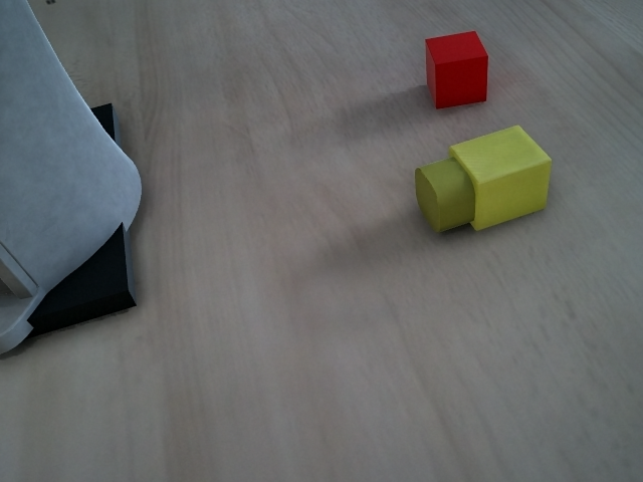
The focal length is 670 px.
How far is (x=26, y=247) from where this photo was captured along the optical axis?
0.981 feet

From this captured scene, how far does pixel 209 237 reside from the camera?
0.345 meters

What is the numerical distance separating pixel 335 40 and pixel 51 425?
12.44 inches

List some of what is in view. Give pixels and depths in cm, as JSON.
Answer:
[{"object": "red cube", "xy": [459, 57], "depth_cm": 37.7}]

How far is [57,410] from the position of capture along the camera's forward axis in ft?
0.926

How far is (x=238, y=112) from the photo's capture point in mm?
424

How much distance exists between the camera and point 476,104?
1.292 feet

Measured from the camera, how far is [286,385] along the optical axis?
0.902 feet

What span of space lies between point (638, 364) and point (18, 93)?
0.275 metres

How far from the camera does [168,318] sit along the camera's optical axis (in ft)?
1.016

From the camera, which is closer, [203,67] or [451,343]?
[451,343]

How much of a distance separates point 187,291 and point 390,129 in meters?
0.154

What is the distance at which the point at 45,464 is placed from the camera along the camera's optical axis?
265 mm

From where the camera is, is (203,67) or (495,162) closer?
(495,162)

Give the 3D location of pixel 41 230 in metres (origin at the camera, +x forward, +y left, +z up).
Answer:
(0.304, 0.127, 0.005)

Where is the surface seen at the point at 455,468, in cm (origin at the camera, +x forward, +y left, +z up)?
(24.0, -4.8, -8.1)

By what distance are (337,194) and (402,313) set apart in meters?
0.088

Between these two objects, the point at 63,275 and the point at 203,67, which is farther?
the point at 203,67
